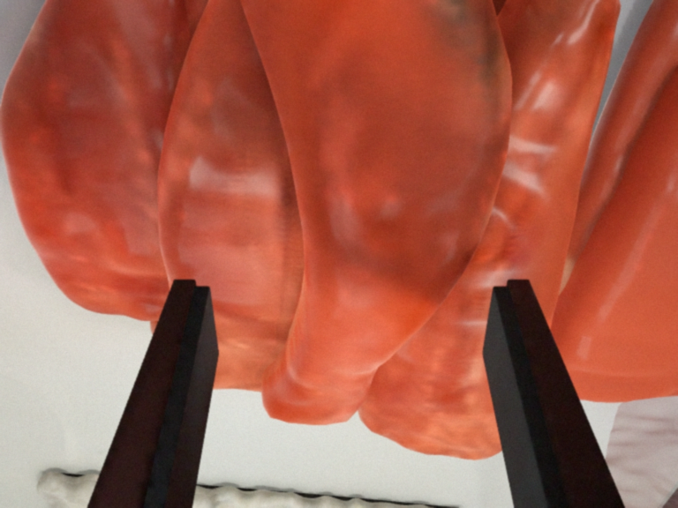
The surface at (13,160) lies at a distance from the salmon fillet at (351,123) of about 0.09 meters.
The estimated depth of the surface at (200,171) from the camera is 0.17 meters.
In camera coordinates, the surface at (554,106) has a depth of 0.15 meters.
